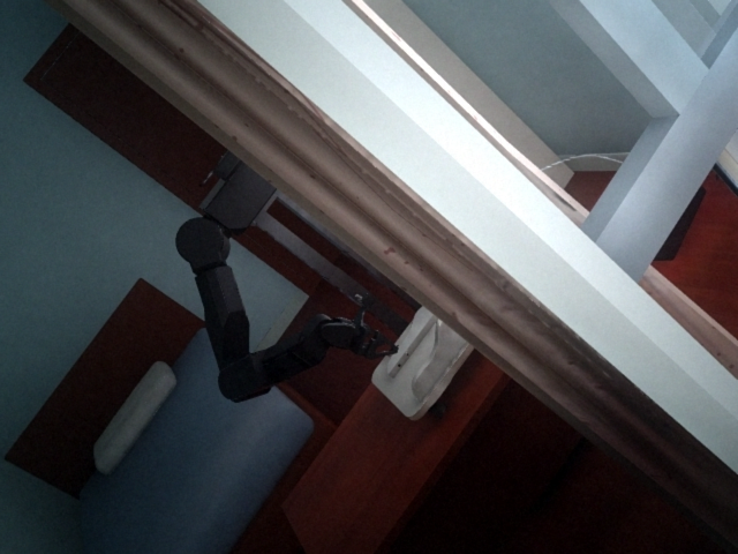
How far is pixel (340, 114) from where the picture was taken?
3.8 ft.
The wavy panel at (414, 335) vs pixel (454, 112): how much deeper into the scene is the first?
2.8 ft.
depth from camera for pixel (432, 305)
4.3 ft.
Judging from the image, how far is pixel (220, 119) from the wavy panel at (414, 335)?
2.8 ft.
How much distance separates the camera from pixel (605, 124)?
9.4 ft.
